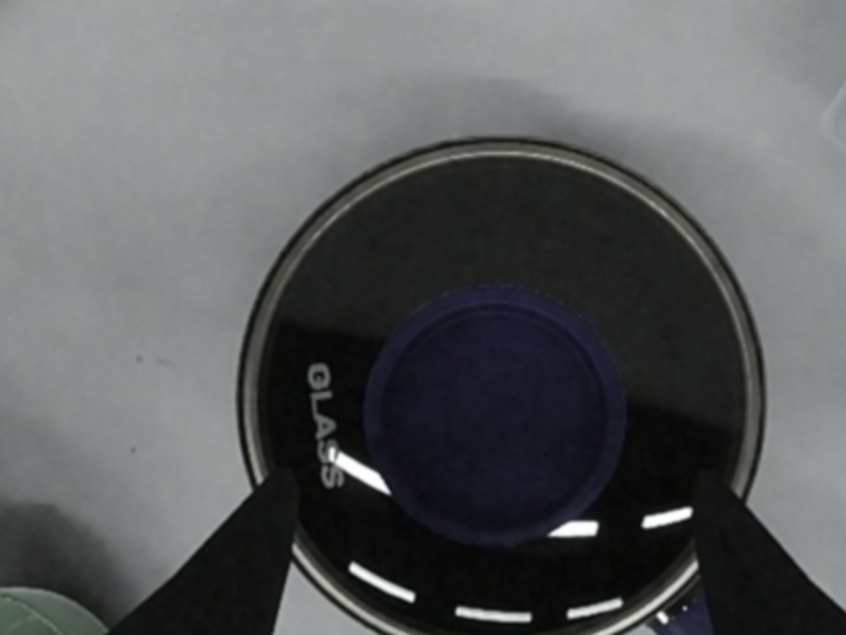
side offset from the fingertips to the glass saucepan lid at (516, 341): right by 0.5 centimeters
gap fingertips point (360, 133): 21.5 centimeters
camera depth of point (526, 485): 16.1 centimeters
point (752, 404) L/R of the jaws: right
